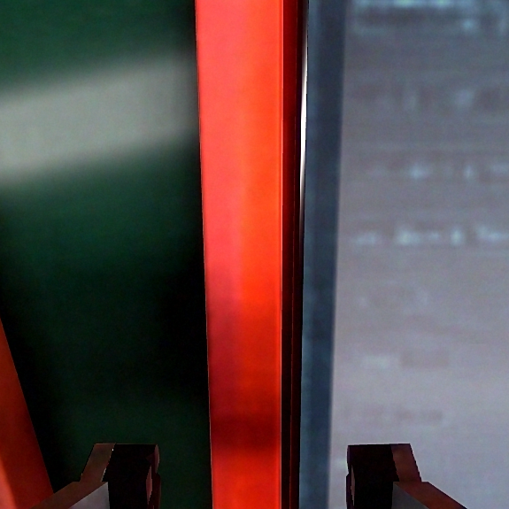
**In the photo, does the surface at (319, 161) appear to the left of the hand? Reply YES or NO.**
NO.

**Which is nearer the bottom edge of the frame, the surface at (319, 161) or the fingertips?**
The fingertips.

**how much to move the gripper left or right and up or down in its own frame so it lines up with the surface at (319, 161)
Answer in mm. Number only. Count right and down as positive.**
[16, -69]

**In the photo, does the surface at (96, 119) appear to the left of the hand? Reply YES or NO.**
YES.

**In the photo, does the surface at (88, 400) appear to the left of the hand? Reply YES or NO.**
YES.

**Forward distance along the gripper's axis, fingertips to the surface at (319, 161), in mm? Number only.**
26

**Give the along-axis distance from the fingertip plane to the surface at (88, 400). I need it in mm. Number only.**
44

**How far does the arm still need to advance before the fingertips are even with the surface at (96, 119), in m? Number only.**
0.044

